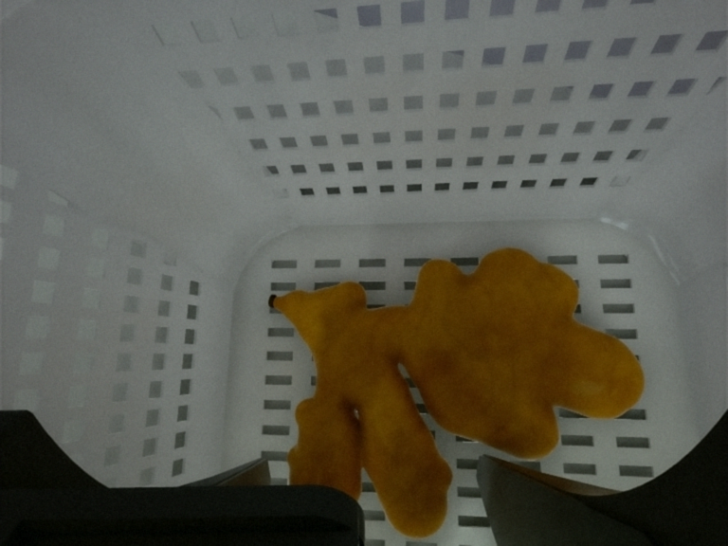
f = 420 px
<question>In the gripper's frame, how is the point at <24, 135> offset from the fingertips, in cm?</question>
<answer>Left: 9.7 centimetres / up: 11.3 centimetres / forward: 1.5 centimetres.</answer>
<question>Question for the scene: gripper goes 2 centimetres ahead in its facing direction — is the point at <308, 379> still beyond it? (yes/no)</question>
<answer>Yes.</answer>
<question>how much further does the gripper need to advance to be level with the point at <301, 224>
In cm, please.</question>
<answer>About 7.7 centimetres.</answer>
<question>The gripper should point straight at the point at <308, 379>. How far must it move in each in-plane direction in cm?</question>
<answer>Left: 2.7 centimetres / up: 1.0 centimetres.</answer>
